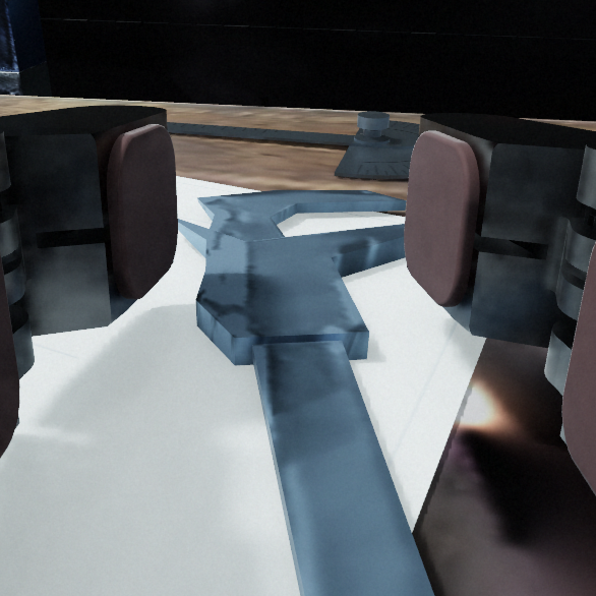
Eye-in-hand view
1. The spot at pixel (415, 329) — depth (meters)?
0.159 m
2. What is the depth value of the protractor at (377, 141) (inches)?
11.5 in
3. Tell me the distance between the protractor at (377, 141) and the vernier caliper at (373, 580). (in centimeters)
23.0 cm
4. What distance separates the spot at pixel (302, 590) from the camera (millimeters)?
88 mm
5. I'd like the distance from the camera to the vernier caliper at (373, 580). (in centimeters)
8.9 cm
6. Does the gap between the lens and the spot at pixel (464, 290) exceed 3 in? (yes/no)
yes
